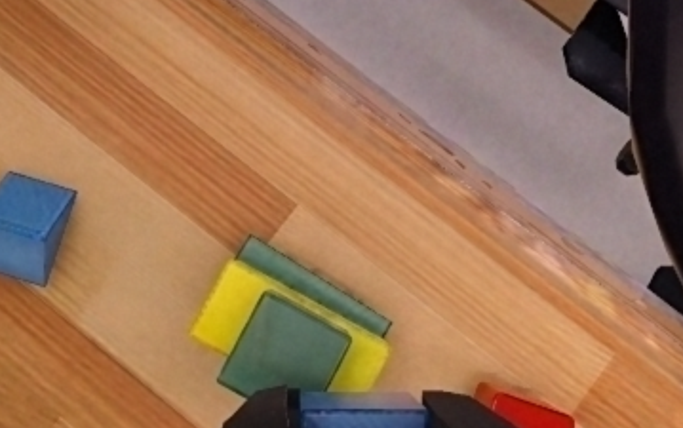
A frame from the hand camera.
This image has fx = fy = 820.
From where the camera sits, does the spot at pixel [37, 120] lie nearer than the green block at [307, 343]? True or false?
false
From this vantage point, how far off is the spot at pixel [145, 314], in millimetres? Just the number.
320
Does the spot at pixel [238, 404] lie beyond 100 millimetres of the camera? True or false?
true
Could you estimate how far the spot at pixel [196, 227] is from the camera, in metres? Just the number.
0.323
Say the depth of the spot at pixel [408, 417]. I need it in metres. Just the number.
0.189
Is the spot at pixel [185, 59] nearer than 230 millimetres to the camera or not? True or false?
false
